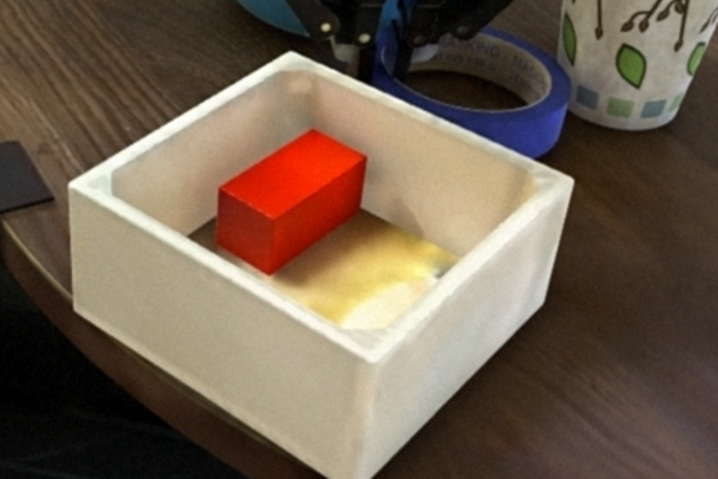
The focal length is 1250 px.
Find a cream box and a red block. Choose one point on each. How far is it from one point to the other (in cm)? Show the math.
Cream box: at (458, 257), depth ~ 50.3 cm
Red block: at (295, 196), depth ~ 48.4 cm
Difference in the image plane ~ 7.1 cm
Depth difference = 50.3 - 48.4 = 1.9 cm
Straight-line distance = sqrt(difference in the image plane**2 + depth difference**2) = sqrt(7.1**2 + 1.9**2) = 7.3 cm
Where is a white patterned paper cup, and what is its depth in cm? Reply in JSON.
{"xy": [625, 14], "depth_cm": 55.7}
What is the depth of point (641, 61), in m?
0.569
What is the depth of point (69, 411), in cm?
183.7
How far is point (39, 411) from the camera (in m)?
1.836
